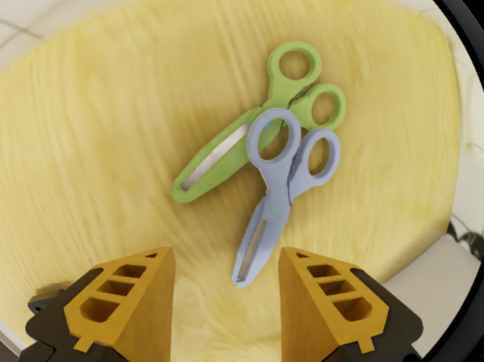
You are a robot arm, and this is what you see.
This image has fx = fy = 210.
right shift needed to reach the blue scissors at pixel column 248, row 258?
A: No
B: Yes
B
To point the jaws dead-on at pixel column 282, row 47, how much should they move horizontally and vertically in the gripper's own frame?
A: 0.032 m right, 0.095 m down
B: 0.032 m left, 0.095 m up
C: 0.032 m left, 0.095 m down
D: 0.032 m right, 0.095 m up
D
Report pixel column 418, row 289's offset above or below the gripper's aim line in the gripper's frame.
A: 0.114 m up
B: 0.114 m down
B
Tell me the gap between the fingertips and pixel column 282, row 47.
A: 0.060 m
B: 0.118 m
B
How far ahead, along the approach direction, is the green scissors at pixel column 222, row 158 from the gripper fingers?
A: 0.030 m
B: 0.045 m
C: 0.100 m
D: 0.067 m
B
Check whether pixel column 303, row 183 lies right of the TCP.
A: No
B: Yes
B
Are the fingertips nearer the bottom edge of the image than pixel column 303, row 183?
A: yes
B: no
A
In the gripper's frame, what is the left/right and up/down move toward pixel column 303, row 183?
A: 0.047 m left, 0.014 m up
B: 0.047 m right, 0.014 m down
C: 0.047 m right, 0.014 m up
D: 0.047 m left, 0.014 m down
C
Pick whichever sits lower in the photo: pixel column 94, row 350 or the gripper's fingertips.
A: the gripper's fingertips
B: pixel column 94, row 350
B
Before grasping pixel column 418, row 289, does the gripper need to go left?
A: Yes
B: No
B
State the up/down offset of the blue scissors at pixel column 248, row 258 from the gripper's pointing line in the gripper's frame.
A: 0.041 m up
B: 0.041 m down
B
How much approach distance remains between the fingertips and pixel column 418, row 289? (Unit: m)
0.019 m
